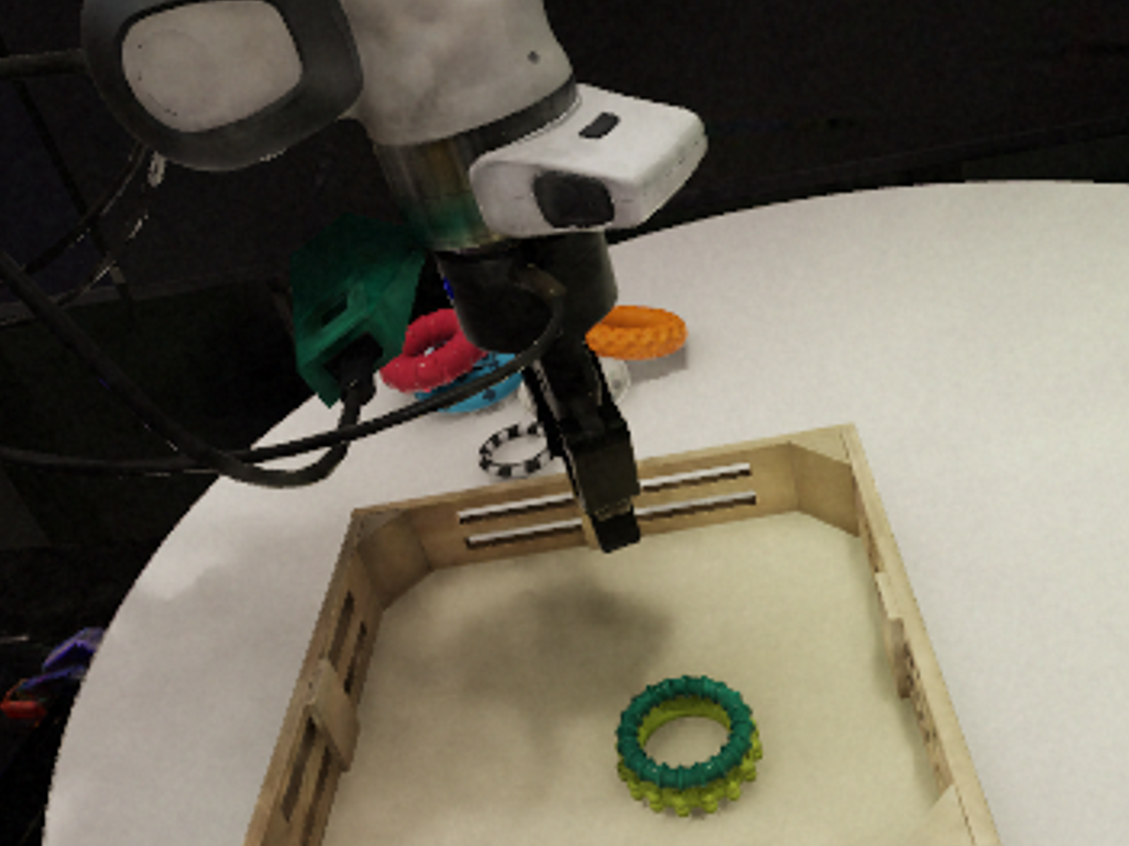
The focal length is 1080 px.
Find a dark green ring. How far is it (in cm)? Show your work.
Position in the image: (632, 718)
Edge pixels: (618, 744), (752, 722)
Size in the image = √((752 − 618)² + (744 − 722)²) = 136 px
Actual size ≈ 6.1 cm
Depth = focal length × actual size / size in the image = 1080 × 6.1 / 136 = 48.4 cm
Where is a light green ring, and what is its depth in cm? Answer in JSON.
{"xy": [644, 789], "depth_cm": 48.6}
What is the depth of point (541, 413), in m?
0.500
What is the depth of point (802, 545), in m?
0.610
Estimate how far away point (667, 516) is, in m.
0.646
